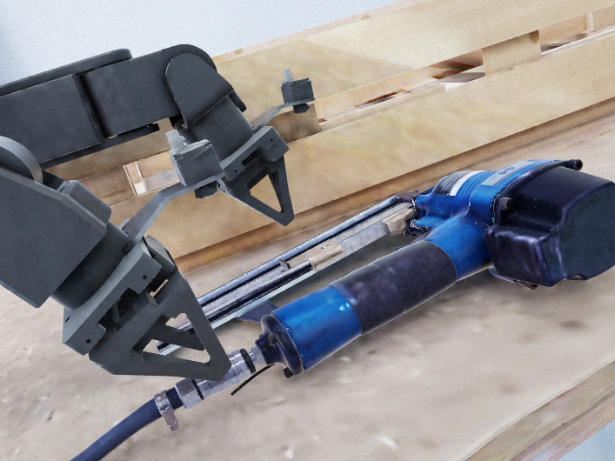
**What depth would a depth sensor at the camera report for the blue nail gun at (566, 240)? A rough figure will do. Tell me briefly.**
Close to 0.37m.

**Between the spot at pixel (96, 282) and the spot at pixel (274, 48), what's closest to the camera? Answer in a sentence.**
The spot at pixel (96, 282) is nearer.

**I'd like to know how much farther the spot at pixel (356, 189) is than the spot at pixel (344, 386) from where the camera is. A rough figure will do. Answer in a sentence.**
The spot at pixel (356, 189) is farther by 0.31m.

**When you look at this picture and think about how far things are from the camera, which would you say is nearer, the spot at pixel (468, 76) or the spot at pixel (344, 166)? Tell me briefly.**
The spot at pixel (344, 166), it seems.

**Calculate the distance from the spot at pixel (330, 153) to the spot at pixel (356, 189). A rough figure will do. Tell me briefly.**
Somewhere around 0.06m.

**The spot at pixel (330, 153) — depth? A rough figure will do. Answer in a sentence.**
I'd say 0.67m.

